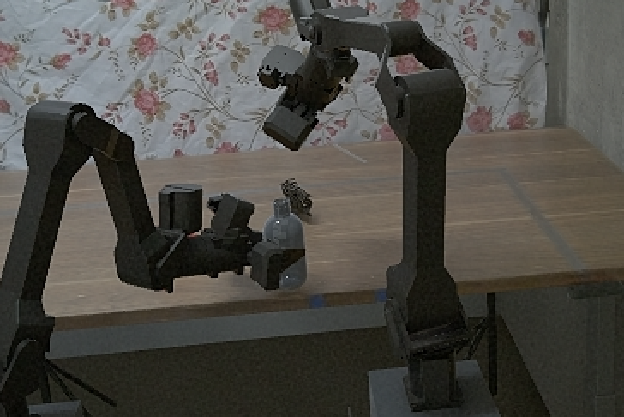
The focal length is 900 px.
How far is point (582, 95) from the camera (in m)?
2.033
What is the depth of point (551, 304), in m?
2.401
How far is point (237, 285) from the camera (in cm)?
139.2
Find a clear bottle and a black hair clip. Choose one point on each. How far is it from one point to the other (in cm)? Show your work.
Clear bottle: pixel (290, 227), depth ≈ 133.2 cm
Black hair clip: pixel (297, 206), depth ≈ 161.0 cm
Offset across the image ≈ 0.9 cm
Depth offset = 161.0 - 133.2 = 27.8 cm
Total distance = sqrt(offset across the image^2 + depth offset^2) = sqrt(0.9^2 + 27.8^2) = 27.8 cm
